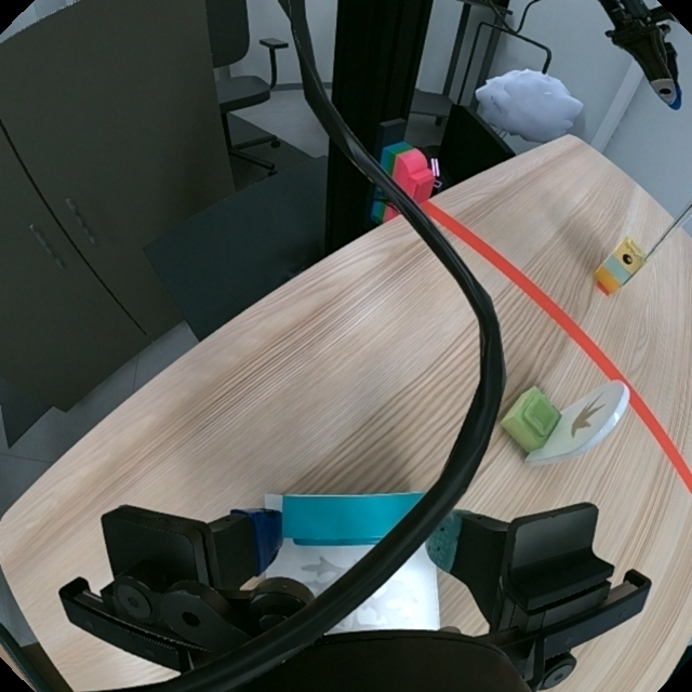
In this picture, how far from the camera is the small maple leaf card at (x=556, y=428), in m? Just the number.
0.182
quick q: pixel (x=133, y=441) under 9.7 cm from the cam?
no
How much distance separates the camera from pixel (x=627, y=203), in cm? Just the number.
40.0
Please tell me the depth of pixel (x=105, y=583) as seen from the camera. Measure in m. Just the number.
0.131
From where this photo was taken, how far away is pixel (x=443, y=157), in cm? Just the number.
142.3
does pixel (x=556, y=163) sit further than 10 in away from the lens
yes
